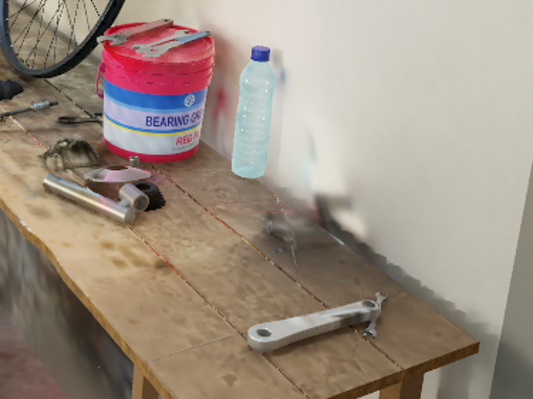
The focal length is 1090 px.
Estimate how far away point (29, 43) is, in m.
2.462
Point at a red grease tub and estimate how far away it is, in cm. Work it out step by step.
Location: (159, 114)
Endpoints: (104, 100), (203, 109)
Size in pixels = sqrt((203 - 104)**2 + (109 - 100)**2) = 99 px
Physical size ~ 17.2 cm
Distance = focal length * physical size / size in pixels = 1090 * 17.2 / 99 = 189.4 cm
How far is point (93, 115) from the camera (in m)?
2.046
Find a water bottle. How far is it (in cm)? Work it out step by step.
Location: (253, 142)
Endpoints: (248, 177), (261, 45)
Size in pixels = sqrt((261 - 248)**2 + (177 - 45)**2) = 133 px
Physical size ~ 22.5 cm
Distance = focal length * physical size / size in pixels = 1090 * 22.5 / 133 = 184.4 cm
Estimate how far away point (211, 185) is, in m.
1.796
